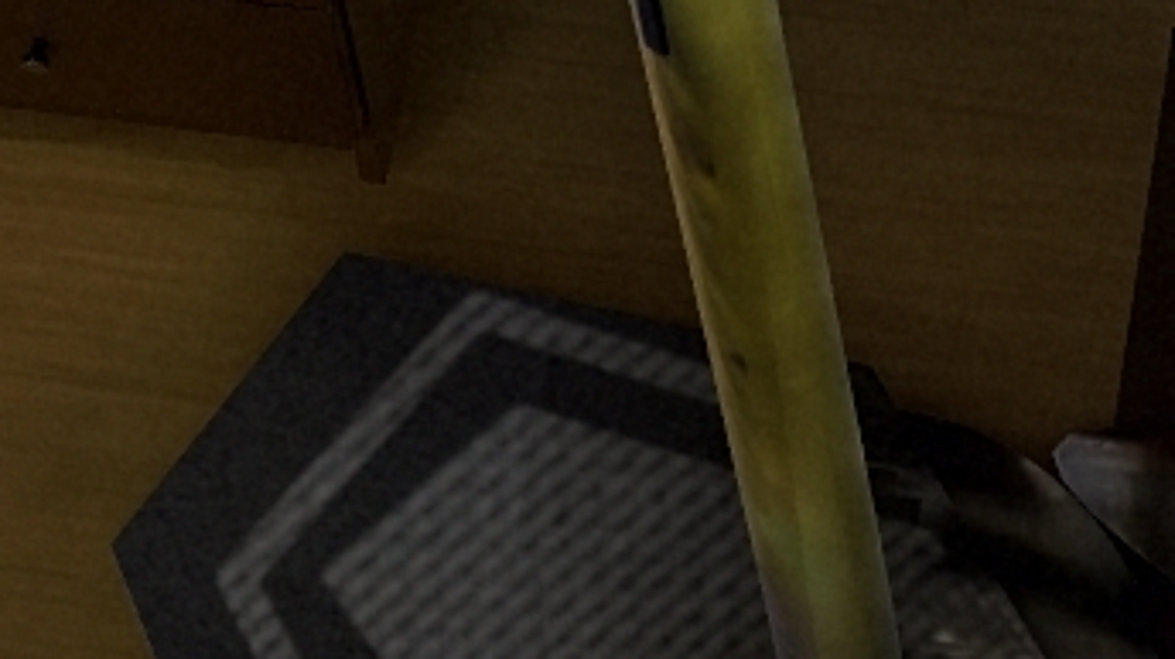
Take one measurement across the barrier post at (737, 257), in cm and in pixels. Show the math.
Physical span ≈ 6.8 cm
Endpoints: (689, 267), (822, 242)
Apparent span = √((822 - 689)² + (267 - 242)²) = 135 px
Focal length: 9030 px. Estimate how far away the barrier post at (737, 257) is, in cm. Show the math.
Depth = focal length · physical span / apparent span = 9030 · 6.8 / 135 = 454.8 cm
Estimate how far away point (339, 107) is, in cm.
513.4
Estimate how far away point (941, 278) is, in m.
5.178
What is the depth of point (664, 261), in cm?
520.8
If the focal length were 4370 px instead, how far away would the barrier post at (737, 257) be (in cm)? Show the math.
Depth = focal length · physical span / apparent span = 4370 · 6.8 / 135 = 220.1 cm
